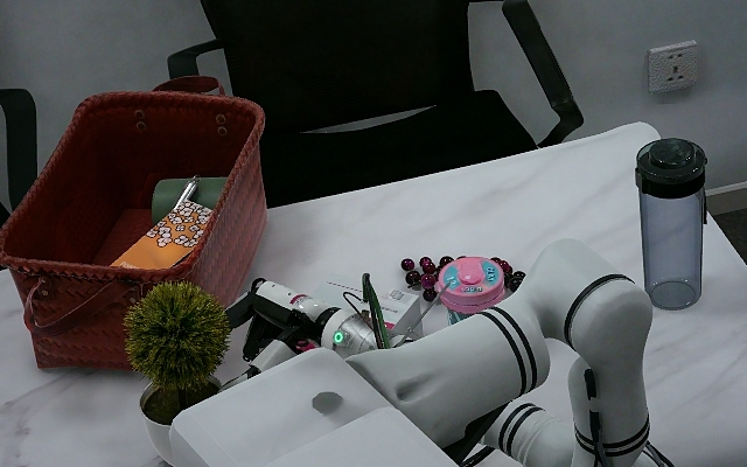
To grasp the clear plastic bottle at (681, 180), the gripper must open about 7 cm.
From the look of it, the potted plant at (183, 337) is 229 cm from the camera.
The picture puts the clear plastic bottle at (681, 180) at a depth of 244 cm.
